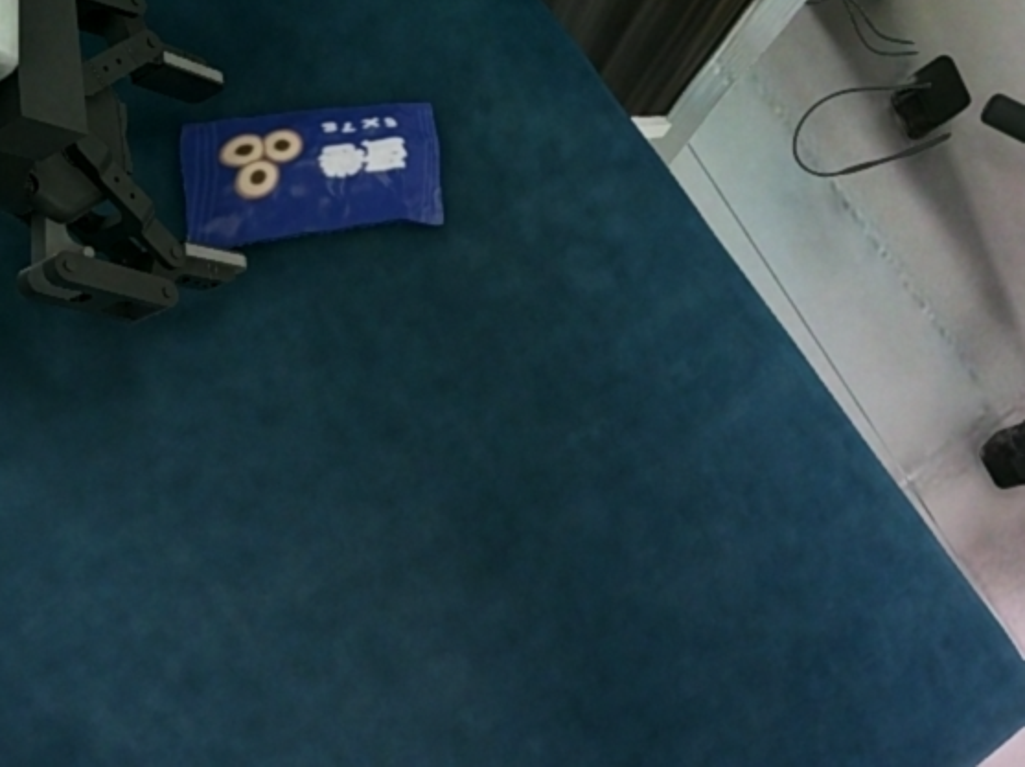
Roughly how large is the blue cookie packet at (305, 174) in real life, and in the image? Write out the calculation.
Actual size ≈ 12.3 cm
Opposite edges: (184, 188), (439, 160)
Size in the image = √((439 − 184)² + (188 − 160)²) = 257 px
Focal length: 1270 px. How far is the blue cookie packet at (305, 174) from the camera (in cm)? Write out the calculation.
Depth = focal length × actual size ÷ size in the image = 1270 × 12.3 ÷ 257 = 60.8 cm
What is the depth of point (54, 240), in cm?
48.3
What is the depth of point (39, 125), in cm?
40.1
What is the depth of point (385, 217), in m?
0.607
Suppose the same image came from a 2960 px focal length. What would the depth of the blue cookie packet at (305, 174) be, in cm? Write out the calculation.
Depth = focal length × actual size ÷ size in the image = 2960 × 12.3 ÷ 257 = 141.7 cm
